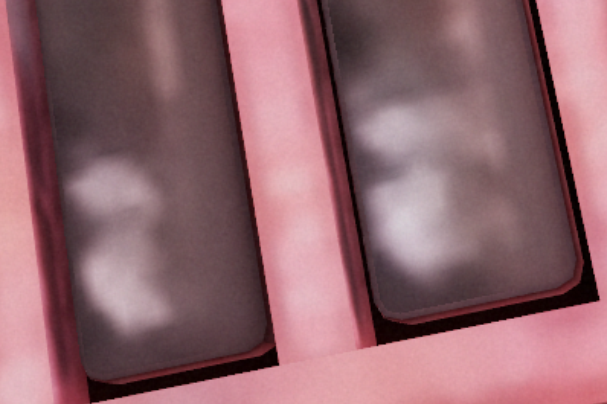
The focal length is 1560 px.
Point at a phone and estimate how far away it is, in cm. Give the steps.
Pixel: (417, 83)
Edges: (338, 96), (539, 53)
Apparent size = √((539 − 338)² + (96 − 53)²) = 206 px
Actual size ≈ 4.8 cm
Distance = focal length × actual size ÷ apparent size = 1560 × 4.8 ÷ 206 = 36.3 cm
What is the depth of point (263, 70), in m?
0.363
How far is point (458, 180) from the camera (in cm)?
35.5
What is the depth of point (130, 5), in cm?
38.4
